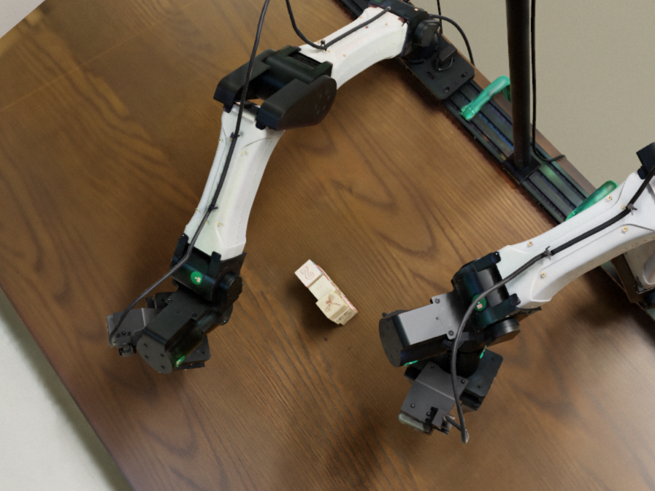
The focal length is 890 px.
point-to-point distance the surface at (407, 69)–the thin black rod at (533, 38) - 1.5 ft
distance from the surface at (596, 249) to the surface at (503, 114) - 1.8 ft
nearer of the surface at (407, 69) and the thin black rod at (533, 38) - the thin black rod at (533, 38)
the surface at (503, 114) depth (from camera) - 4.4 ft
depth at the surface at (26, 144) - 5.1 ft
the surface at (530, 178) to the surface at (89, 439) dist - 2.8 ft
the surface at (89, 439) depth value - 5.0 ft
